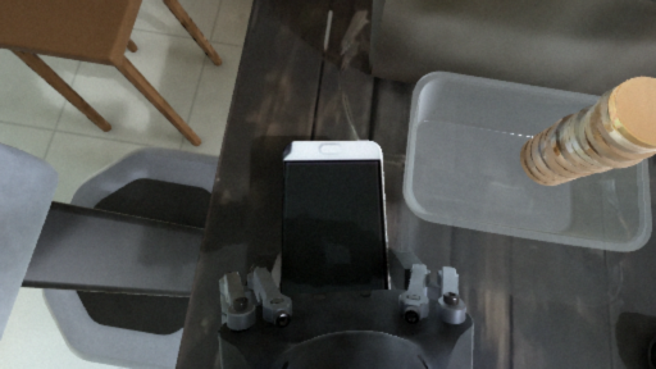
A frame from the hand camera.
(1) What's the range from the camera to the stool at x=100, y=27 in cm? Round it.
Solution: 63 cm.
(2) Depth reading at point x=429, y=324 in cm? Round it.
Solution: 11 cm.
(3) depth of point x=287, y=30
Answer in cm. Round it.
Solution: 31 cm.
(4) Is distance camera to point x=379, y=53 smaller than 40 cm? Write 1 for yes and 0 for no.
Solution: 1
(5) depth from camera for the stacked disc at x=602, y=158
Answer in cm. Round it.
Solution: 22 cm.
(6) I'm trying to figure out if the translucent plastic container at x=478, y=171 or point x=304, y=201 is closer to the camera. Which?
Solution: Point x=304, y=201.
